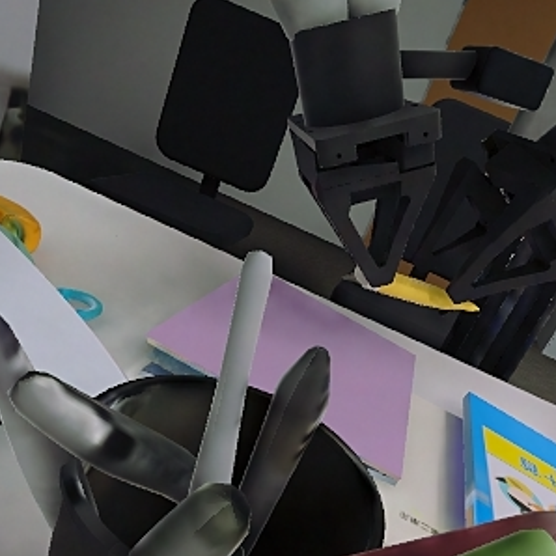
[request] For this image, is the glossy grey pen located at (83,418) less than 2 inches away from the camera?
[reply] No
[request] For this image, is the spot at pixel (549,204) less than 7 inches away from the camera?
[reply] No
[request] For this image, is the spot at pixel (454,221) less than 200 inches away from the camera?
[reply] Yes
[request] For this image, is the spot at pixel (204,153) less than 160 inches away from the camera?
[reply] Yes
[request] For this image, is the spot at pixel (163,471) less than 10 inches away from the camera?
[reply] Yes
[request] For this image, is the spot at pixel (471,444) less than 20 inches away from the camera?
[reply] Yes
